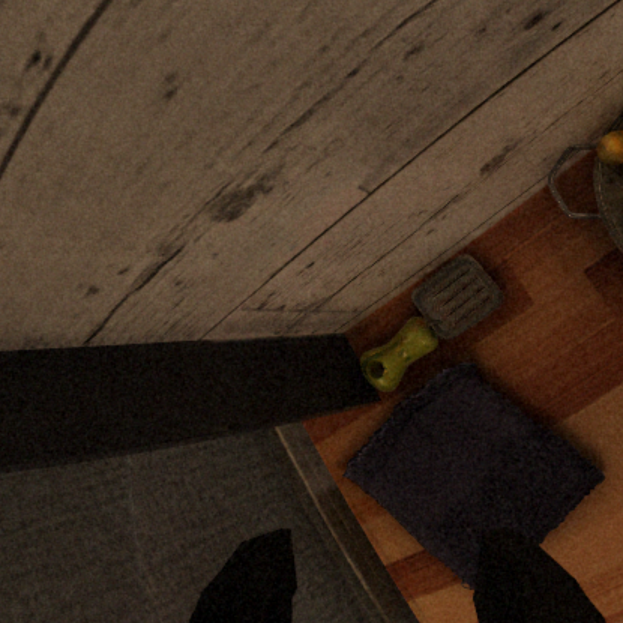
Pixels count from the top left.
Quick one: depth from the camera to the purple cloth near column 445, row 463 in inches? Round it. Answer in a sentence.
The purple cloth near column 445, row 463 has a depth from the camera of 10 inches.
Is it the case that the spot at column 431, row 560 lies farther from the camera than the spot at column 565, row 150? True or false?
true
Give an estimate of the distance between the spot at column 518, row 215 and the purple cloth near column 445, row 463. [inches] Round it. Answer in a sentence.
Going straight from the spot at column 518, row 215 to the purple cloth near column 445, row 463 covers 6 inches.
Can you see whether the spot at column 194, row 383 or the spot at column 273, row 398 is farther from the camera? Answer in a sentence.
Seen from the camera, of the spot at column 194, row 383 and the spot at column 273, row 398 the further one is the spot at column 273, row 398.
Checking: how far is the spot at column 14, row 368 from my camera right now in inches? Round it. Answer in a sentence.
The picture puts the spot at column 14, row 368 at a depth of 5 inches.
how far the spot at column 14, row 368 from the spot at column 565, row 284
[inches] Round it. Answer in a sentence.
distance from the spot at column 14, row 368 to the spot at column 565, row 284 is roughly 9 inches
